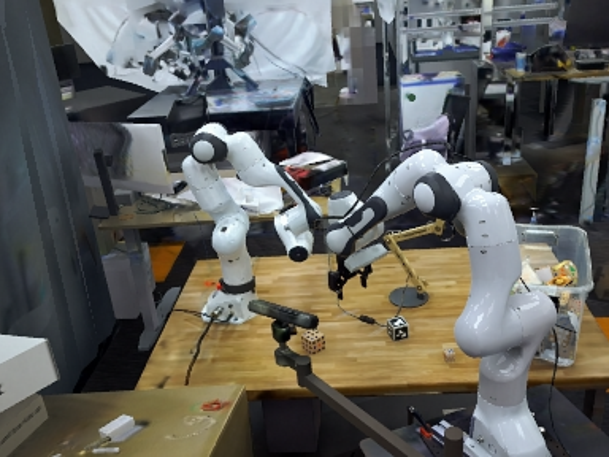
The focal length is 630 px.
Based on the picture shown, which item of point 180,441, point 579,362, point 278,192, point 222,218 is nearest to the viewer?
point 180,441

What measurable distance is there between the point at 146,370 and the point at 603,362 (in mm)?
1456

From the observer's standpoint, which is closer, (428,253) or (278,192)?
(428,253)

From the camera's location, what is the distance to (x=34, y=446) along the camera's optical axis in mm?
1792

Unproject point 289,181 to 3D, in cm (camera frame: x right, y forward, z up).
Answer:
(-5.0, 212.4, 15.8)

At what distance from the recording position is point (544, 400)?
173.2cm

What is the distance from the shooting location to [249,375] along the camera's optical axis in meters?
2.017

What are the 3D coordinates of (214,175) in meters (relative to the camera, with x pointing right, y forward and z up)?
(-0.303, 2.143, 0.180)

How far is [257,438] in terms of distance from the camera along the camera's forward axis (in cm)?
258.6

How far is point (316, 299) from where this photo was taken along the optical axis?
2409 mm

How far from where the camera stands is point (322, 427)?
8.559 ft

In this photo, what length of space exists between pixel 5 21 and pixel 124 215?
1005mm

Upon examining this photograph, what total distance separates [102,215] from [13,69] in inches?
31.05

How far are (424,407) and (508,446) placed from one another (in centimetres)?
127.3

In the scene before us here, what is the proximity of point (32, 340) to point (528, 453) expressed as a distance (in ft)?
4.575

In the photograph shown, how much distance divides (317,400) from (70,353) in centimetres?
137.0

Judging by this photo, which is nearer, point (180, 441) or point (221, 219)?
point (180, 441)

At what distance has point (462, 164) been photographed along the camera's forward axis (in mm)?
1430

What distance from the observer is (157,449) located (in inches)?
68.14

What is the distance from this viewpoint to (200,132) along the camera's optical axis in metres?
2.050

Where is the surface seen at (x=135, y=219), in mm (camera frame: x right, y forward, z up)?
(-827, 3111, 43)

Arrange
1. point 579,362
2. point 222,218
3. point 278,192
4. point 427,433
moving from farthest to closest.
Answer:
point 278,192 → point 222,218 → point 579,362 → point 427,433

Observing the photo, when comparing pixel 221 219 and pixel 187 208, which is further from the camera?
pixel 187 208
